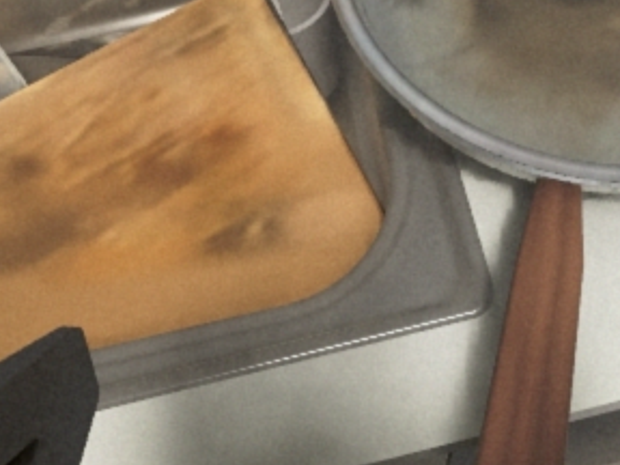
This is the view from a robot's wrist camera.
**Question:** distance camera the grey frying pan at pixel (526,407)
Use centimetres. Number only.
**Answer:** 24

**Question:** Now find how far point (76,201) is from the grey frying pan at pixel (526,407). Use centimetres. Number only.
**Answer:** 34

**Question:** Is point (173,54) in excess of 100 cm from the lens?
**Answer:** no

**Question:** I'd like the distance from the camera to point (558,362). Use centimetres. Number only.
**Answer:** 24

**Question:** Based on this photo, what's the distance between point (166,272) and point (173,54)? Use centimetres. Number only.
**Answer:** 13

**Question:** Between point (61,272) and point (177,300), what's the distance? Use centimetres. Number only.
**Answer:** 8

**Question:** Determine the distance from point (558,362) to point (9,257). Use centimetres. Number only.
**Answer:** 38

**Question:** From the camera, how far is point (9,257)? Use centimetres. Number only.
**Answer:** 51

